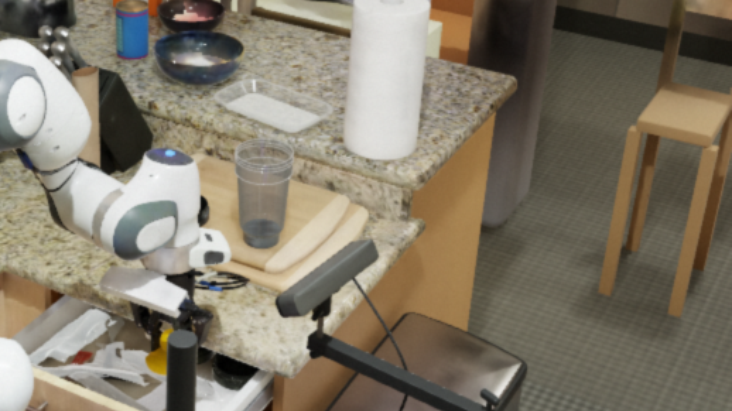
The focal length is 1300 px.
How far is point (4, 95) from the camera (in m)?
1.444
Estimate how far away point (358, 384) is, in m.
2.299
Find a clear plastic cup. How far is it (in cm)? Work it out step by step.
Position in the image: (263, 222)
Edge pixels: (264, 138), (264, 248)
Apparent span = 248 - 138 = 110 px
True span: about 18.8 cm
Depth = focal length * true span / apparent span = 1300 * 18.8 / 110 = 222.2 cm
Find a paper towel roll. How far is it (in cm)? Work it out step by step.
Position in the image: (387, 24)
Edge pixels: (347, 70), (423, 78)
Apparent span = sqrt((423 - 347)^2 + (78 - 70)^2) = 76 px
True span: about 13.5 cm
Depth = focal length * true span / apparent span = 1300 * 13.5 / 76 = 230.9 cm
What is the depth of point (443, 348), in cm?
239.5
